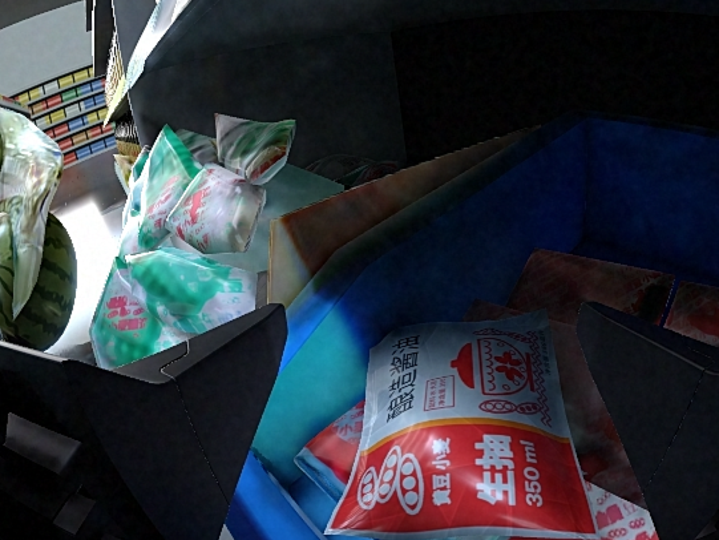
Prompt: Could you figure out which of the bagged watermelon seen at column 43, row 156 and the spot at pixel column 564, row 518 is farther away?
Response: bagged watermelon seen at column 43, row 156

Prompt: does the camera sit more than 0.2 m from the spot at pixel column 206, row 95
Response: Yep

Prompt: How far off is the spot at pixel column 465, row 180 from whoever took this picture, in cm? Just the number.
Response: 27.0

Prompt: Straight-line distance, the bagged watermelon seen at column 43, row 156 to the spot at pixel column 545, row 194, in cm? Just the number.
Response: 68.5

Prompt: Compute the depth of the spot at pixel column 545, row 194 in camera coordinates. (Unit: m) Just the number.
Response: 0.316

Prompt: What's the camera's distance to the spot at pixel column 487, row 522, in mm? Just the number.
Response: 122

